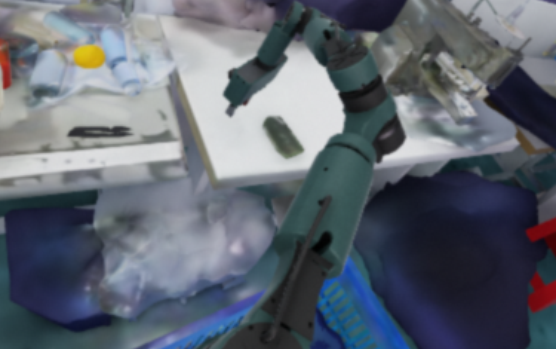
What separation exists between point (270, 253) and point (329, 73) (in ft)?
4.370

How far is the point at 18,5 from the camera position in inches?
38.17

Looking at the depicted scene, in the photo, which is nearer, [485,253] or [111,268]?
[111,268]

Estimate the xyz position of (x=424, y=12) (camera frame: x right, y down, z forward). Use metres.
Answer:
(0.489, -0.534, 1.166)

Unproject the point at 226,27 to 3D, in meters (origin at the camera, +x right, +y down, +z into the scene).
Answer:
(-0.154, -0.462, 1.165)

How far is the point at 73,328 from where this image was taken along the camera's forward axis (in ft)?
4.187

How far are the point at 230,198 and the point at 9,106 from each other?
2.126 ft

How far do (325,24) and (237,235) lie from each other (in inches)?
34.09

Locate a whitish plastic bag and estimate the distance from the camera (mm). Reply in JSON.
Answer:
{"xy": [171, 239], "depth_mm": 1262}

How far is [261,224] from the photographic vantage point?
1.342 metres

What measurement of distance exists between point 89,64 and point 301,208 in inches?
30.24

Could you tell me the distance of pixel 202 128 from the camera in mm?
926

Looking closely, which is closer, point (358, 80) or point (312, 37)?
point (358, 80)

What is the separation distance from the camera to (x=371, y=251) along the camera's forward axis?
1.733m

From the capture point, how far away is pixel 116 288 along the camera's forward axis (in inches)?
45.86

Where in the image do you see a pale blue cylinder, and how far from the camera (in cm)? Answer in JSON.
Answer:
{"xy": [45, 66], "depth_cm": 83.6}

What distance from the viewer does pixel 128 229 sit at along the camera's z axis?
1.263 meters

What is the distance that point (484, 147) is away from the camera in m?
1.314

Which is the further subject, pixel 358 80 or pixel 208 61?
pixel 208 61
